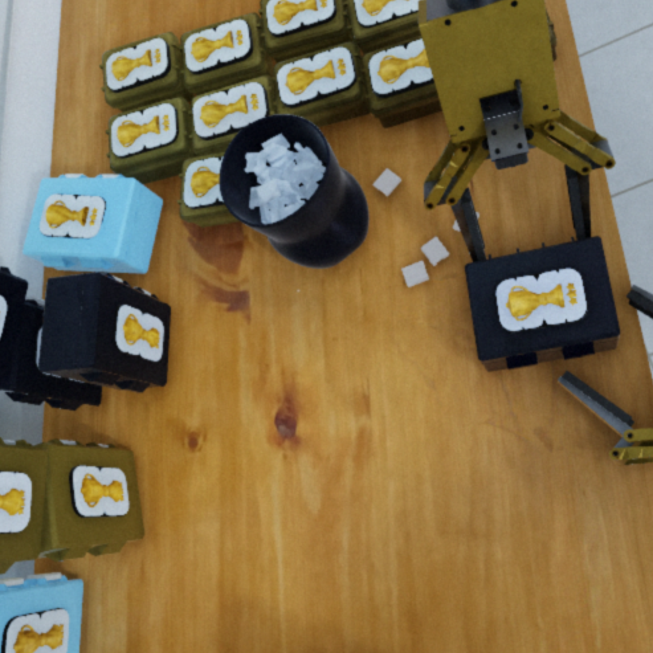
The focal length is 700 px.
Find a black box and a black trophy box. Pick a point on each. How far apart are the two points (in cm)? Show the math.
Black box: at (110, 337), depth: about 63.2 cm
Black trophy box: at (507, 313), depth: about 59.1 cm
Difference in the image plane: about 35.6 cm
Depth difference = 63.2 - 59.1 = 4.1 cm
Total distance = sqrt(difference in the image plane^2 + depth difference^2) = sqrt(35.6^2 + 4.1^2) = 35.8 cm
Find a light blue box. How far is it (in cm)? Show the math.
Position in the image: (118, 241)
Edges: (90, 271), (94, 177)
Span in the image = sqrt((94 - 90)^2 + (271 - 177)^2) = 94 px
Real span: about 9.9 cm
Depth = focal length * real span / span in the image = 700 * 9.9 / 94 = 73.7 cm
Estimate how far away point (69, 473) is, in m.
0.612
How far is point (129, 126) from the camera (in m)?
0.738
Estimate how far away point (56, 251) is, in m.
0.718
